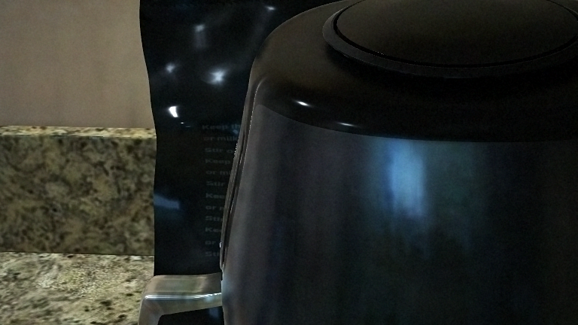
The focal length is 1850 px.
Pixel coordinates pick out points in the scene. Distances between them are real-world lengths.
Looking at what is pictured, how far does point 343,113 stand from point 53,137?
0.572m

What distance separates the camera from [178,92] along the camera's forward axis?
4.280 feet

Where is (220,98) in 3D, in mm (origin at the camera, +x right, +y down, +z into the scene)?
(-48, -45, 1297)

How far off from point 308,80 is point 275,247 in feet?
0.300

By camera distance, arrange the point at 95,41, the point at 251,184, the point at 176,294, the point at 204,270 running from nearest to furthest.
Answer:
the point at 251,184 < the point at 176,294 < the point at 204,270 < the point at 95,41

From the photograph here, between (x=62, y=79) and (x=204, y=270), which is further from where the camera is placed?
(x=62, y=79)

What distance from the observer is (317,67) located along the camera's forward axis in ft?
3.273

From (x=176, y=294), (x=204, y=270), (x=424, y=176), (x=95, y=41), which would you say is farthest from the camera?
(x=95, y=41)

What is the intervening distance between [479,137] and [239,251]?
0.536 ft

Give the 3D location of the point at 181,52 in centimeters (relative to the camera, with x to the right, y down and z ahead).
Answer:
(-7.7, -7.8, 130.8)

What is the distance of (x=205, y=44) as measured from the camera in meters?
1.305

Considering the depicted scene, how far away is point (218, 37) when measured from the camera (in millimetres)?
1302

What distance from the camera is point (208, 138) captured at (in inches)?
51.15

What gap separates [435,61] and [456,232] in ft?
0.303

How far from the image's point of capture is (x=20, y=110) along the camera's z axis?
1497 mm

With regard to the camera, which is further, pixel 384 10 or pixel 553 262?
pixel 384 10

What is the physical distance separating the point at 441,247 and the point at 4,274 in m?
0.625

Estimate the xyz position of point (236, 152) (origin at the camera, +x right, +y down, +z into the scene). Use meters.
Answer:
(-0.030, -0.006, 1.046)

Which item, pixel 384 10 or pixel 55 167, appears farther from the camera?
pixel 55 167

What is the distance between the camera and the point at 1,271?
1497 mm

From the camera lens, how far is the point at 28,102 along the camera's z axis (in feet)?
4.901

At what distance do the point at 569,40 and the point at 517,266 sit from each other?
0.435 feet

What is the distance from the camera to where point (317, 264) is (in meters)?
0.973
